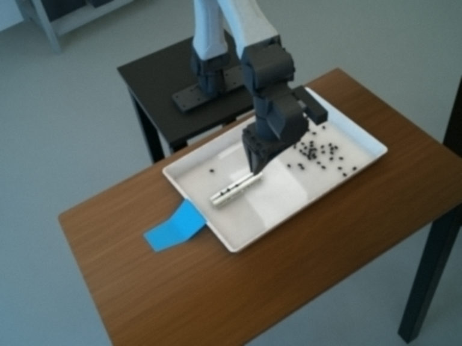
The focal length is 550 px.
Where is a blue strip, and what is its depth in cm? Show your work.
Pixel: (184, 226)
Opposite edges: (152, 246), (198, 209)
Size in the image = √((198 - 152)² + (246 - 209)²) = 59 px
Physical size ≈ 11.5 cm
Depth = focal length · physical size / size in the image = 550 · 11.5 / 59 = 107.2 cm
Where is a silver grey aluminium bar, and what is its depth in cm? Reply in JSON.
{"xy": [249, 180], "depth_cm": 112.0}
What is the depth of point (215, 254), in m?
1.04
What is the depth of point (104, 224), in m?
1.11
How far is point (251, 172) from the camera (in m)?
1.10
